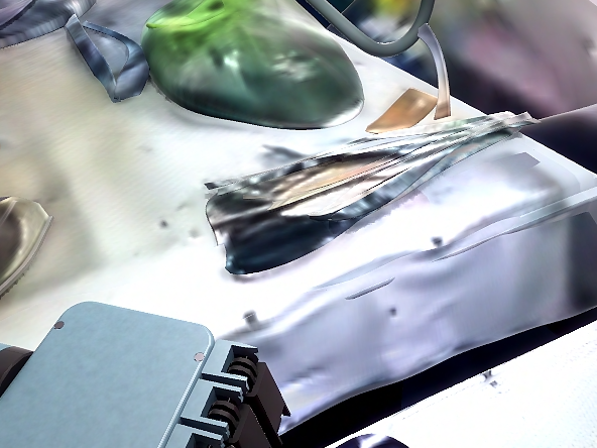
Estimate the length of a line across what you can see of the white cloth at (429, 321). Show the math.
Physical size ≈ 10.6 cm
Opposite edges: (404, 256), (445, 359)
Size in pixels = √((445 − 404)² + (359 − 256)²) = 111 px
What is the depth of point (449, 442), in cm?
41.5
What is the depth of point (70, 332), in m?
0.318
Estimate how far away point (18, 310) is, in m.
0.468
